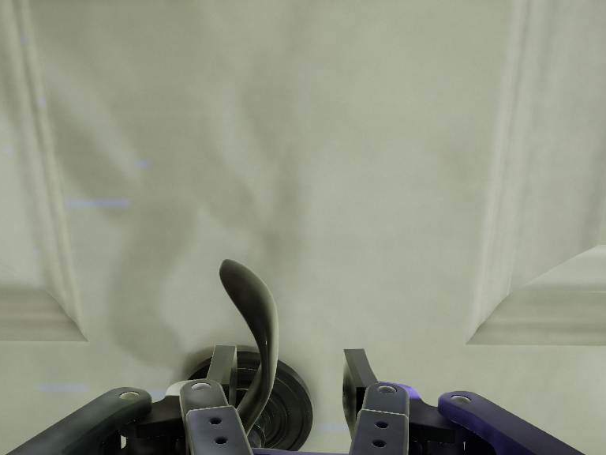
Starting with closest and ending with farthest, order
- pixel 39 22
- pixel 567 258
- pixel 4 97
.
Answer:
pixel 39 22 < pixel 4 97 < pixel 567 258

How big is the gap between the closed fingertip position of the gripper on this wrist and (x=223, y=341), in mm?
62

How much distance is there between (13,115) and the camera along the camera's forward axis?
9.10 inches

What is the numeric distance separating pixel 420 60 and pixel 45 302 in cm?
19.6

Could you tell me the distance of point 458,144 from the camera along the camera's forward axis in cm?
22.7

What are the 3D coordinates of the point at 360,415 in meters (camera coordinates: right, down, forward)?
(0.013, 0.044, 0.137)

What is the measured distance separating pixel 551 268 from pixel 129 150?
0.185 metres

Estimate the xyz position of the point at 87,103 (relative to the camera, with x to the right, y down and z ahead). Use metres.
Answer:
(-0.083, -0.048, 0.219)

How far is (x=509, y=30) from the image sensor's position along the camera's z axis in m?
0.211

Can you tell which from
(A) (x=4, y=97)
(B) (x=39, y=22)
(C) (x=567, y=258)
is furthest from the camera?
(C) (x=567, y=258)

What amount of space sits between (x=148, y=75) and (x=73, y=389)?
15.5 cm

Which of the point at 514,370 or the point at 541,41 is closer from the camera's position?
the point at 541,41

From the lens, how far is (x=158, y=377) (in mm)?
269

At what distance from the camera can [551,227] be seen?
24.8 cm

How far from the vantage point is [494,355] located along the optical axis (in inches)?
10.41

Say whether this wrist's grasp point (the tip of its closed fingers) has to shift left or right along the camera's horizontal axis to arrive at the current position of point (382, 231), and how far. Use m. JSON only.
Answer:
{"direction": "right", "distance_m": 0.038}

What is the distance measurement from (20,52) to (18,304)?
116 mm

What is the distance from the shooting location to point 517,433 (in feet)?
0.455

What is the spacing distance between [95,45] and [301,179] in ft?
0.306

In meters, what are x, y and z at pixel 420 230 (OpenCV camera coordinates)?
(0.048, 0.001, 0.240)

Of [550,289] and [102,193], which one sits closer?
[102,193]

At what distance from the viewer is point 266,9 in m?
0.207

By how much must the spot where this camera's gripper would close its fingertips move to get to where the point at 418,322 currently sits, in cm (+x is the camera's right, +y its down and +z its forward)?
(5.6, -1.0, 5.0)

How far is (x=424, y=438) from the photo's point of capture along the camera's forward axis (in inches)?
6.11

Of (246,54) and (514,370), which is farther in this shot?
(514,370)

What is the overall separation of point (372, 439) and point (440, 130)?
13.4cm

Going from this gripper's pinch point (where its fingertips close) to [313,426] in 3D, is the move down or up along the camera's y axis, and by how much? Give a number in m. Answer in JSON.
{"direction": "down", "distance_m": 0.045}
